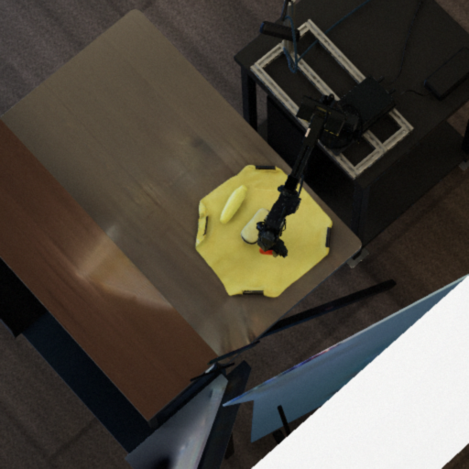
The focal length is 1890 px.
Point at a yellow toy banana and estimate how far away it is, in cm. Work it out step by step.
Location: (240, 196)
Edge pixels: (222, 222), (244, 185)
Span in the image = sqrt((244 - 222)^2 + (222 - 185)^2) = 43 px
True span: about 10.5 cm
Distance = focal length * true span / span in the image = 1890 * 10.5 / 43 = 461.5 cm
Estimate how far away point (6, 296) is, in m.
4.498
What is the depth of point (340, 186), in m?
5.160
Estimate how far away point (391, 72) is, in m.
4.643
